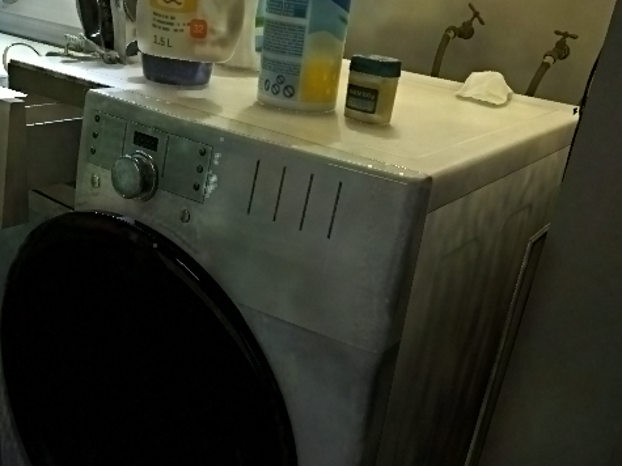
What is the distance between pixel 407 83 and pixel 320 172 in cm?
60.1

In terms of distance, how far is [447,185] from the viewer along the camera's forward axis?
75.4 cm

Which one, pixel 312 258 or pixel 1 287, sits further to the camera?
pixel 1 287

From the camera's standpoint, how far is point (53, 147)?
3.003 ft

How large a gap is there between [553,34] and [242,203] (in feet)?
3.246

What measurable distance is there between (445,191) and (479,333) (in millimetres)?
367

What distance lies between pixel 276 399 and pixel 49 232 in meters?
0.389

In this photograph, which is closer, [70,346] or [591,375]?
[591,375]

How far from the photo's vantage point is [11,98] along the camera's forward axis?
2.737 feet

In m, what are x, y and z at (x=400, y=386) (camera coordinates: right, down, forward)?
(0.102, 0.177, 0.828)

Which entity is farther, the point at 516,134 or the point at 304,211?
the point at 516,134

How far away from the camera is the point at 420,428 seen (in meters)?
0.958

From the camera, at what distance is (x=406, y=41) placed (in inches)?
66.05

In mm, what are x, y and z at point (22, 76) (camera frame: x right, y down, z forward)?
(-414, -225, 1033)

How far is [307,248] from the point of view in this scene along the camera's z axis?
76.0 cm

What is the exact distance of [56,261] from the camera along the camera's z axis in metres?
0.951

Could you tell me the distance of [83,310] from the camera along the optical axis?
971 millimetres
